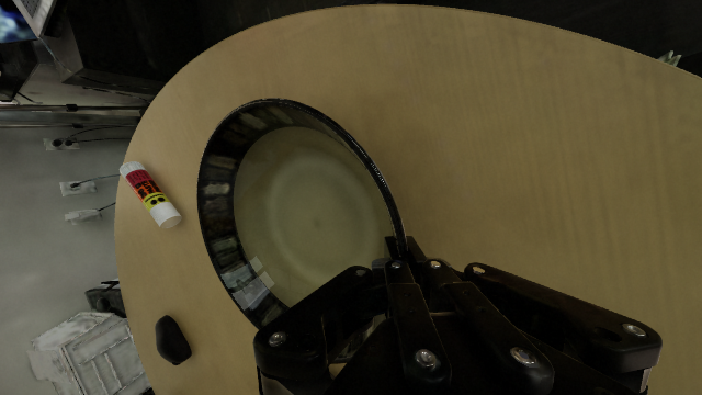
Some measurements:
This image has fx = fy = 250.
- How far would I have to move to get from the black computer mouse seen at [168, 340] to the glue stick seen at [142, 181] in a straight line? Measure in centimetres.
= 29.6
- Say how far the spot at pixel [359, 101] is from the spot at pixel [695, 323]. Measure in centimetres.
= 26.4
- From the viewpoint of this shot, is the spot at pixel [695, 323] under 8 centimetres away?
= no
